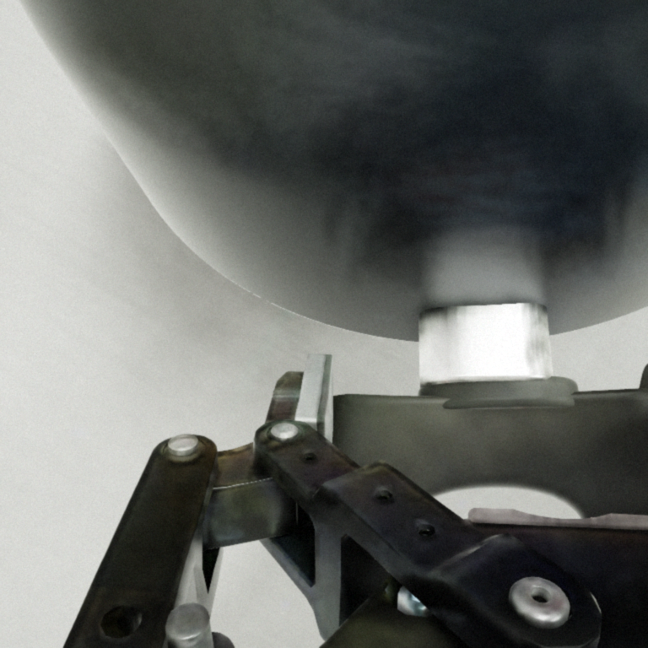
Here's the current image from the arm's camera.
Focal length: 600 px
**I need to know which is nearer the camera, pixel column 63, row 441 or pixel column 365, row 107. Reply in plain English.**
Pixel column 365, row 107, I think.

**Is pixel column 608, row 206 nearer the camera than pixel column 434, row 302, or is it the reverse? Reply in plain English.**
Looks like pixel column 608, row 206.

**How far is pixel column 305, row 56 from where the picture was taken (centimetres)? Reply in plain English.**
That's 8.9 cm.

